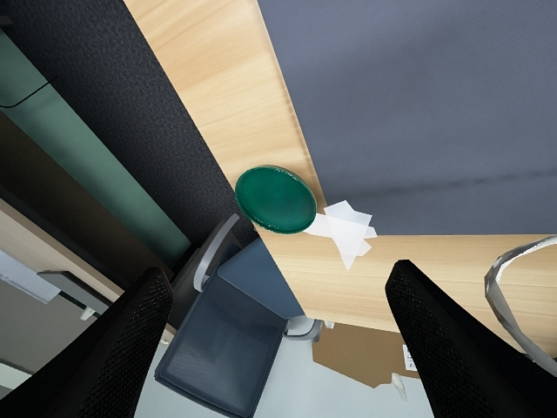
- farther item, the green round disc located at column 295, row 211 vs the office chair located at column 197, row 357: The office chair
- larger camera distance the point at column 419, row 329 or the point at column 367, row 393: The point at column 367, row 393
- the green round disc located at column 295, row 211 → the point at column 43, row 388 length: 19.9 centimeters
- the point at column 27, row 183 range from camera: 106.7 centimeters
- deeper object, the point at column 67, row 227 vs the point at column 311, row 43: The point at column 67, row 227
